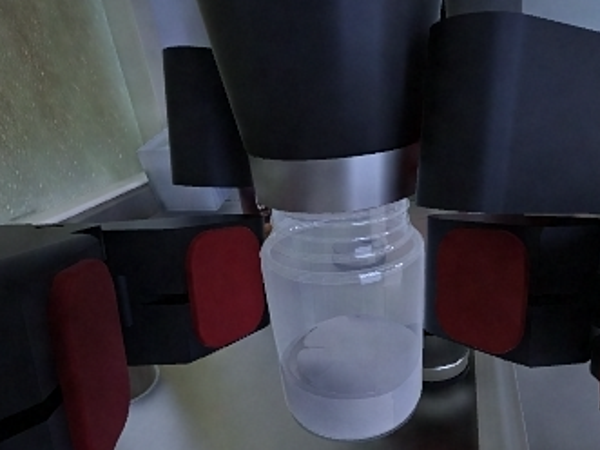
The difference in camera distance, the surface at (191, 131) minus the surface at (321, 4), is 45 mm.
The black grinder cap at (296, 109) lies at roughly 105 mm from the camera.
Looking through the camera, the clear jar at (343, 276) is about 118 mm away.
When the surface at (499, 234) and the surface at (463, 398) are compared by distance to the camera, the closer is the surface at (499, 234).
The surface at (84, 414) and the surface at (236, 225) differ in depth, and the closer of them is the surface at (84, 414).
The real-world distance between the clear jar at (343, 276) and the black grinder cap at (296, 109) is approximately 43 mm.
The surface at (434, 173) sits 97 mm from the camera.
Between the surface at (236, 225) and the surface at (321, 4), the distance is 67 mm.
